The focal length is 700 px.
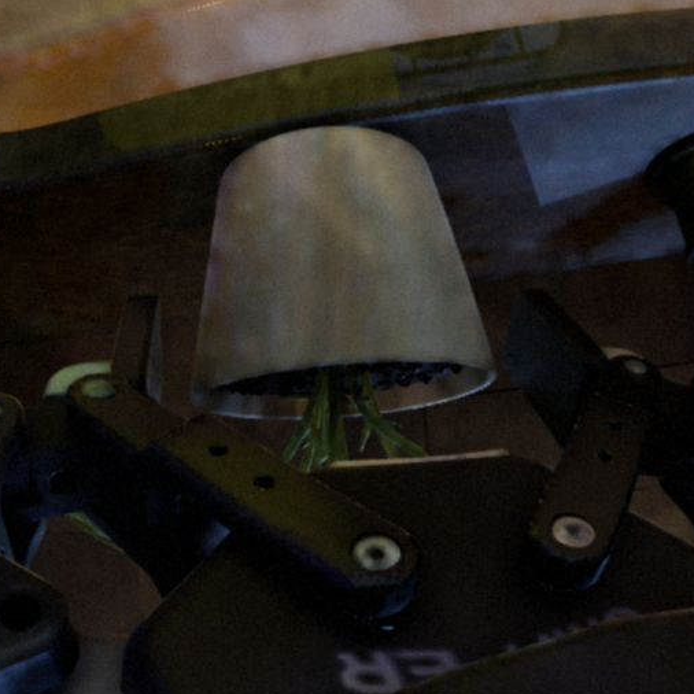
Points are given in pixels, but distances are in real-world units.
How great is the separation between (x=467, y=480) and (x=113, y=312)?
0.232m

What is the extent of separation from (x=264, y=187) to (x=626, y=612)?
0.404ft

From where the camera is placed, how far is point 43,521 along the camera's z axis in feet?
0.373

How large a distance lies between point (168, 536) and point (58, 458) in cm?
2.4

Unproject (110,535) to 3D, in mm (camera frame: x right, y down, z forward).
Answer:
(-40, 34, 114)

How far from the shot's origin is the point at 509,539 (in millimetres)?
91

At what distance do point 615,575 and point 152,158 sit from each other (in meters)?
0.149

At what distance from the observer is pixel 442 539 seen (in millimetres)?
91

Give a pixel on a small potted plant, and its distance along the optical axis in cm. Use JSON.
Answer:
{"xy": [305, 214], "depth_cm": 15.6}

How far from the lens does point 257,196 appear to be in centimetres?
16.3

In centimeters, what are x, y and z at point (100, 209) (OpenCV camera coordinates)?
(-7.4, -4.2, 19.9)

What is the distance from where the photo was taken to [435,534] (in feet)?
0.301

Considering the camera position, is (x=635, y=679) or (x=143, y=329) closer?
(x=635, y=679)

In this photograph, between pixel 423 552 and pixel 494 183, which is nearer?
pixel 423 552

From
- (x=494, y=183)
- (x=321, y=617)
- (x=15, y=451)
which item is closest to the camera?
(x=321, y=617)

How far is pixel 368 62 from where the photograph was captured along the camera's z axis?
0.555 ft

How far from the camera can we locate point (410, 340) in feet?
0.480

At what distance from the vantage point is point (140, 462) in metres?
0.097
